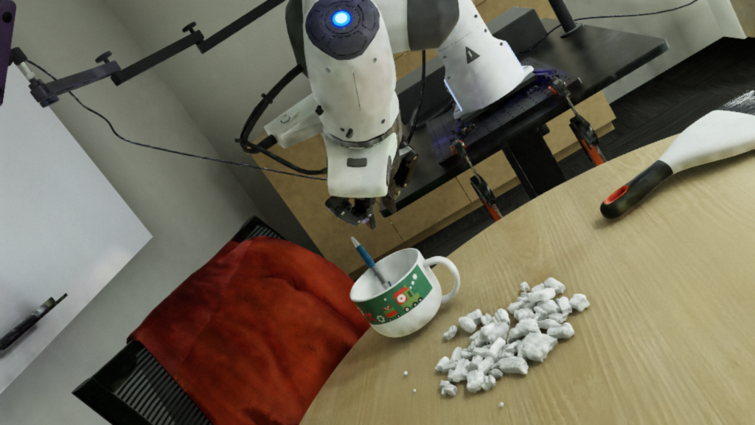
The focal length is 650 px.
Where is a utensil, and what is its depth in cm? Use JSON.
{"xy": [731, 132], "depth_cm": 82.9}
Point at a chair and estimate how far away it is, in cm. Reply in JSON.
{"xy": [126, 386], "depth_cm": 88.9}
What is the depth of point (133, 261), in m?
2.390
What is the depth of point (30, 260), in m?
1.888
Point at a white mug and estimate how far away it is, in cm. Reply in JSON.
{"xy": [419, 293], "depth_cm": 89.0}
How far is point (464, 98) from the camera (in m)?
1.324
